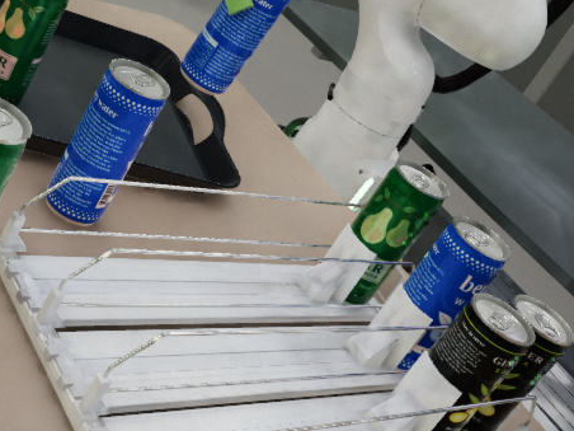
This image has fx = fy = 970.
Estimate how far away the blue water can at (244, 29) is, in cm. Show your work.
Real size ≈ 5.1 cm
Endpoints: (216, 10), (260, 41)
Size in pixels = sqrt((260 - 216)^2 + (41 - 10)^2) = 54 px
Depth = focal length * real size / size in pixels = 970 * 5.1 / 54 = 91.6 cm
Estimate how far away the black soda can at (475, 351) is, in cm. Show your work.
Real size ≈ 7.6 cm
Endpoints: (450, 382), (512, 308)
Size in pixels = sqrt((512 - 450)^2 + (382 - 308)^2) = 97 px
Depth = focal length * real size / size in pixels = 970 * 7.6 / 97 = 76.0 cm
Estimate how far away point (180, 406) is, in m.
0.66
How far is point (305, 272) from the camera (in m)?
0.85
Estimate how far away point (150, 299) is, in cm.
73.5
